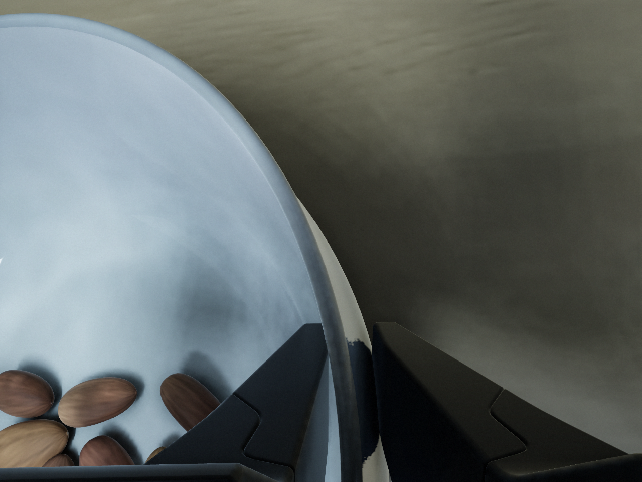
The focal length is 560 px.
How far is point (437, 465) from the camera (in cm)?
6.8
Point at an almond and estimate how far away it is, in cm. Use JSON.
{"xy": [121, 394], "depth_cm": 14.8}
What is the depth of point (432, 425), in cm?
6.9
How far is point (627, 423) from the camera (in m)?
0.139
